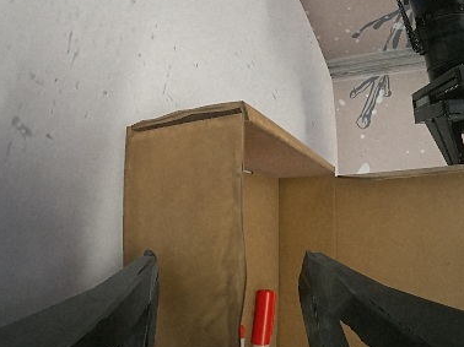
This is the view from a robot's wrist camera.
Prompt: Which is the closer one to the gripper tips, the spot at pixel column 166, row 249 or the spot at pixel column 106, row 204?
Response: The spot at pixel column 166, row 249

Prompt: What is the depth value of the spot at pixel column 362, row 204? Measure in inches.
Response: 7.9 in

Prompt: State whether the spot at pixel column 362, row 204 appears left or right of the gripper.
Response: Right

